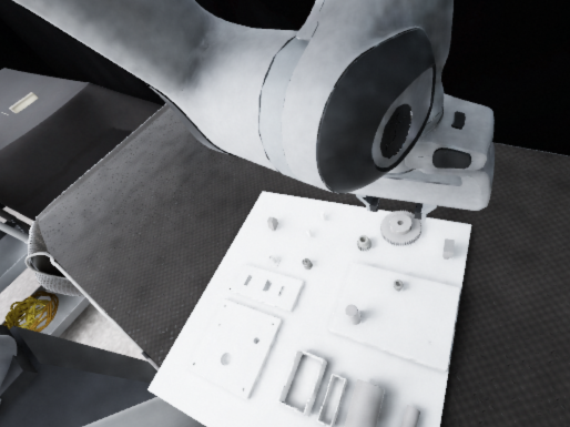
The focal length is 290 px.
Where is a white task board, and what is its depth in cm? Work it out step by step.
Position in the image: (245, 329)
Edge pixels: (172, 347), (445, 390)
Apparent span = sqrt((445 - 172)^2 + (390 - 347)^2) = 276 px
Actual span: about 38.9 cm
Distance from the camera = focal length * actual span / apparent span = 290 * 38.9 / 276 = 40.9 cm
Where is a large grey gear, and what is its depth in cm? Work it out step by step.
Position in the image: (399, 234)
Edge pixels: (380, 228), (421, 228)
Apparent span = 421 - 380 = 41 px
Actual span: about 6.1 cm
Distance from the camera = focal length * actual span / apparent span = 290 * 6.1 / 41 = 43.1 cm
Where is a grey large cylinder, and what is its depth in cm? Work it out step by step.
Position in the image: (364, 425)
Edge pixels: (348, 409), (378, 416)
Apparent span = sqrt((378 - 348)^2 + (416 - 409)^2) = 31 px
Actual span: about 3.4 cm
Distance from the camera = focal length * actual span / apparent span = 290 * 3.4 / 31 = 31.8 cm
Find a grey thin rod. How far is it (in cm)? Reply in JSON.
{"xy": [413, 414], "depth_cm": 32.4}
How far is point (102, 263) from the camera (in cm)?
61.7
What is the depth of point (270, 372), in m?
0.403
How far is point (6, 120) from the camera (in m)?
1.349
